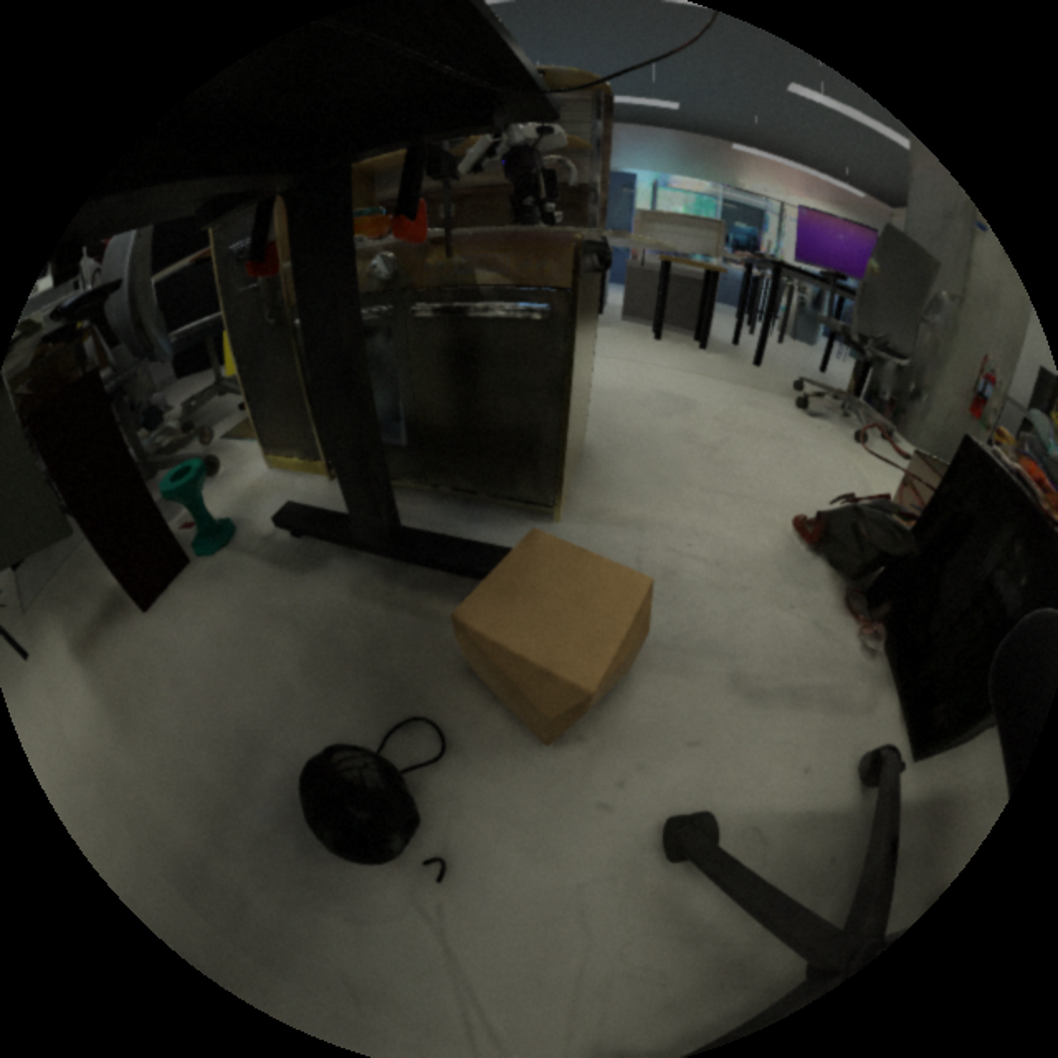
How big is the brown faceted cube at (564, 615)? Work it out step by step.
Real size ≈ 23.0 cm
Endpoints: (491, 689), (618, 562)
Apparent size = √((618 − 491)² + (689 − 562)²) = 180 px
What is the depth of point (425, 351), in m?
0.629
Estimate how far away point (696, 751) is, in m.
0.438
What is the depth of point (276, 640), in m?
0.549
